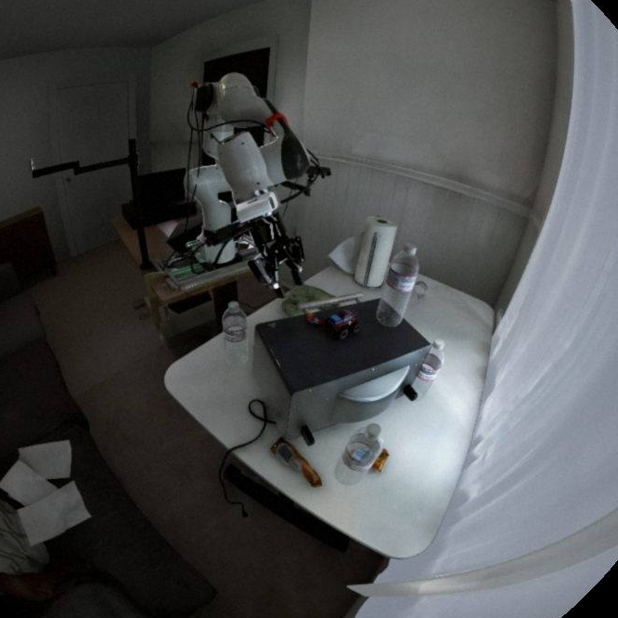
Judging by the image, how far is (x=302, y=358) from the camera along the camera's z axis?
555 millimetres

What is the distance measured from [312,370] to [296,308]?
0.659 ft

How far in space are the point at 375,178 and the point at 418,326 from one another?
1145 millimetres

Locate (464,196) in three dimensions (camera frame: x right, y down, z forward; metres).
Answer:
(0.925, -0.647, 1.450)

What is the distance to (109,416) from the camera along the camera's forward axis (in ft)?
4.176

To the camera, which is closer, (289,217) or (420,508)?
(420,508)

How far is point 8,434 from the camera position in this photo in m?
0.633

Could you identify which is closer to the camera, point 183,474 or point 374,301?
point 374,301

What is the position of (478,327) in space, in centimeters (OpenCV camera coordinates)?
(70.1, 8.1, 106.1)

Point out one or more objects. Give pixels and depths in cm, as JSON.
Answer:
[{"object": "white paper towel roll", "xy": [355, 247], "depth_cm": 122.4}, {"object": "black toaster oven", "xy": [289, 355], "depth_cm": 55.7}, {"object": "water bottle", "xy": [356, 462], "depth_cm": 46.4}, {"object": "orange snack packet", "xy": [277, 449], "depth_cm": 57.9}]

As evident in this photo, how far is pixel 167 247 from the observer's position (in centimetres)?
132.3

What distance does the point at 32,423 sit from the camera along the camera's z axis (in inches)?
28.11

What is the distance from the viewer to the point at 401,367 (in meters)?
0.622

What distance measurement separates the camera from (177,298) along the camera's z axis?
1.020 m

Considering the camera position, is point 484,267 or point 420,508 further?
point 484,267

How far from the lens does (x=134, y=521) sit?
1.958 ft

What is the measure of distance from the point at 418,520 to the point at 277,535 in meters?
0.799

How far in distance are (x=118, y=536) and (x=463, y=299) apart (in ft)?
5.304
